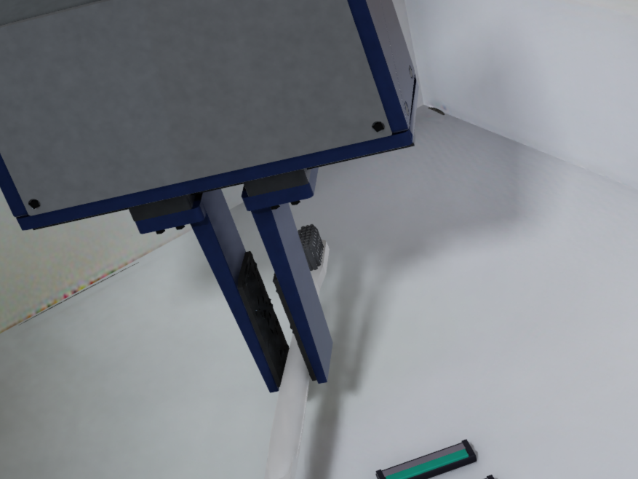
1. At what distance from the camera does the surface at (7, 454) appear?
about 85.7cm
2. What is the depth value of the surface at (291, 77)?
about 70.5cm
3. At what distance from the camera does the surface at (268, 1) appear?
about 68.9cm
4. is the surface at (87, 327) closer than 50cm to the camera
no
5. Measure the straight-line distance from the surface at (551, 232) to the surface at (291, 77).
about 23.8cm
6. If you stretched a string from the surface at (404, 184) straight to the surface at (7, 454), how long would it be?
about 24.3cm
